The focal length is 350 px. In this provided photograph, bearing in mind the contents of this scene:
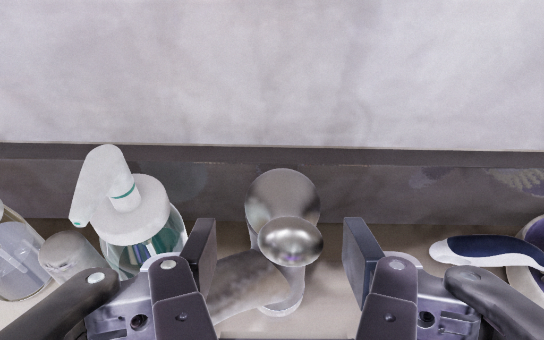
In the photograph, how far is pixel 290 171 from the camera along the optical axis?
0.220m

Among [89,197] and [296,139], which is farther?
[296,139]

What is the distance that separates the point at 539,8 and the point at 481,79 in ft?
0.184

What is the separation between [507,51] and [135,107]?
0.944 feet

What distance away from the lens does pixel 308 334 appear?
3.16 inches

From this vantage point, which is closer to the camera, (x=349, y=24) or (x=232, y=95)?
(x=349, y=24)

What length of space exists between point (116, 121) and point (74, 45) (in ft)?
0.241

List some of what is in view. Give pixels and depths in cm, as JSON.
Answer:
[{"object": "faucet handle", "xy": [272, 215], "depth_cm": 16.6}, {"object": "scrub brush", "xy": [508, 252], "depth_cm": 30.3}]

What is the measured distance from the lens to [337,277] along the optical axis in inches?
13.85

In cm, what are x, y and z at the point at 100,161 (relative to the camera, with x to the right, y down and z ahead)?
(-11.1, -0.5, 22.5)

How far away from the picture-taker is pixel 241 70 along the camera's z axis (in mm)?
262

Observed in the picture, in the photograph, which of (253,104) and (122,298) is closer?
(122,298)

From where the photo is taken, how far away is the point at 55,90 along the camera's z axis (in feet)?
0.911

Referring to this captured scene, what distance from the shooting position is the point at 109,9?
0.745ft

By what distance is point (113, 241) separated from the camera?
256 millimetres

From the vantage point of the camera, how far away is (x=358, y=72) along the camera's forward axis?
0.262 meters

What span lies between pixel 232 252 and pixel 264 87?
0.598 ft

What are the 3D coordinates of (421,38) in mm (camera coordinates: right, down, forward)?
(104, -91, 240)
